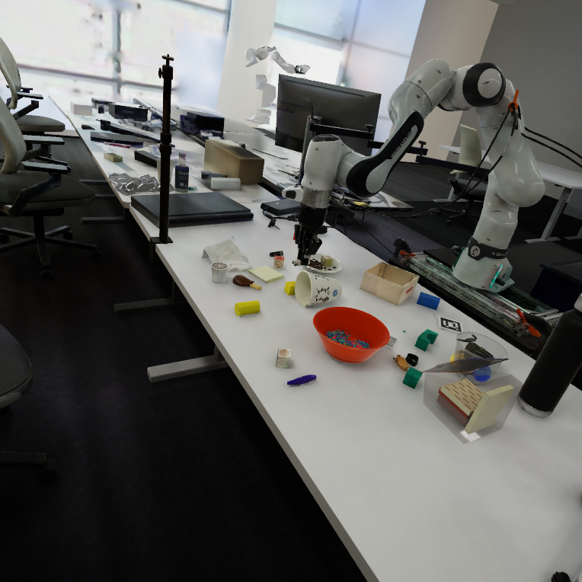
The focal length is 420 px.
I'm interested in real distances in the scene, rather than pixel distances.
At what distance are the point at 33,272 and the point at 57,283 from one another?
0.614ft

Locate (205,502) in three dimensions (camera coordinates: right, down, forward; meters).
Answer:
(-0.277, 0.683, 1.373)

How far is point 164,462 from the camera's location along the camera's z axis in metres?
1.478

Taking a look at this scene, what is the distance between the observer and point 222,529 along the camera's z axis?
51.39 inches

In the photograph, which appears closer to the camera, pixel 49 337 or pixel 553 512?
pixel 553 512

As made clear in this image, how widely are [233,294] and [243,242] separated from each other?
1.234 feet

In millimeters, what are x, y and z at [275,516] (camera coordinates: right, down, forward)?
(-50, 729, 1371)

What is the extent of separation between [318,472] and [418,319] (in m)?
0.644

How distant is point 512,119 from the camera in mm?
1148

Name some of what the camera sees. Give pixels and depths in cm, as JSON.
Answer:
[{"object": "clear plastic container", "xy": [485, 406], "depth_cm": 75.8}, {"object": "black bottle", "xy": [563, 362], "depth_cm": 83.7}, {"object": "large carton", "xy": [250, 170], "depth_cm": 214.6}, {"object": "closed black laptop", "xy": [182, 214], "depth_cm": 150.1}, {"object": "orange bowl", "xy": [330, 316], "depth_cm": 103.0}, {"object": "dark bin", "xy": [563, 287], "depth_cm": 135.1}]

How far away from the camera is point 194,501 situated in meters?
1.368

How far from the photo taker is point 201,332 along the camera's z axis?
219.1cm

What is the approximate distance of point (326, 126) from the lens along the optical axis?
4.773ft

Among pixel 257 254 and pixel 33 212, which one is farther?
pixel 33 212

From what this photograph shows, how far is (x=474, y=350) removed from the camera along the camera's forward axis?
970mm

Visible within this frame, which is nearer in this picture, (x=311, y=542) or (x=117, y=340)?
(x=311, y=542)

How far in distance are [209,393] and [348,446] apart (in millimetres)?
1173

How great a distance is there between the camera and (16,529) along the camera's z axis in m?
1.202
